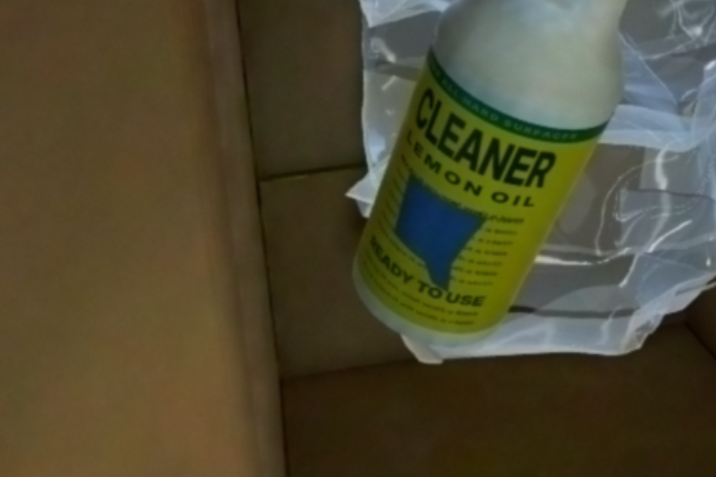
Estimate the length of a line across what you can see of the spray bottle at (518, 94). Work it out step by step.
Actual size ~ 6.3 cm
Edge pixels: (424, 61), (606, 125)
Size in the image = sqrt((606 - 424)**2 + (125 - 61)**2) = 193 px
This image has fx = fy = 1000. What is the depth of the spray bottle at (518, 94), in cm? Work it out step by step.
Depth = focal length * actual size / size in the image = 1000 * 6.3 / 193 = 32.6 cm
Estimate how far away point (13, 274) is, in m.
0.140
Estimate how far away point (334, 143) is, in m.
0.432
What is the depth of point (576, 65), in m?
0.310
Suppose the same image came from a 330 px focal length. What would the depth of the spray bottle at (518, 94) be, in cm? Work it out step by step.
Depth = focal length * actual size / size in the image = 330 * 6.3 / 193 = 10.8 cm
